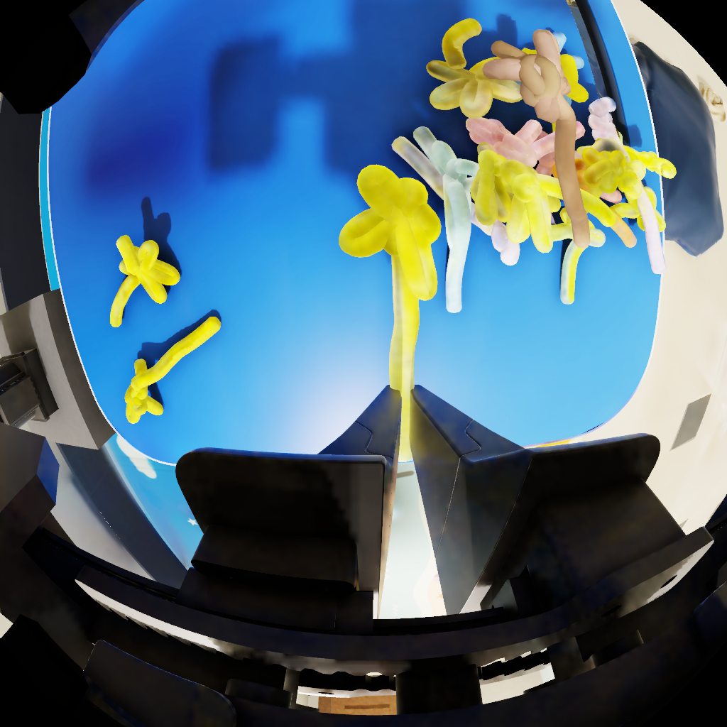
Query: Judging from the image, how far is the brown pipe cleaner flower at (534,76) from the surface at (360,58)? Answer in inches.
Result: The distance separating the brown pipe cleaner flower at (534,76) and the surface at (360,58) is roughly 3.2 inches.
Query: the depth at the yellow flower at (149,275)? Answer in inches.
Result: The camera sees the yellow flower at (149,275) at a depth of 5.0 inches.
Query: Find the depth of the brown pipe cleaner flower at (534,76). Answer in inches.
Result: The scene depth at the brown pipe cleaner flower at (534,76) is 2.5 inches.
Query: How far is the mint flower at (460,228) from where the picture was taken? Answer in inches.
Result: The picture puts the mint flower at (460,228) at a depth of 4.6 inches.
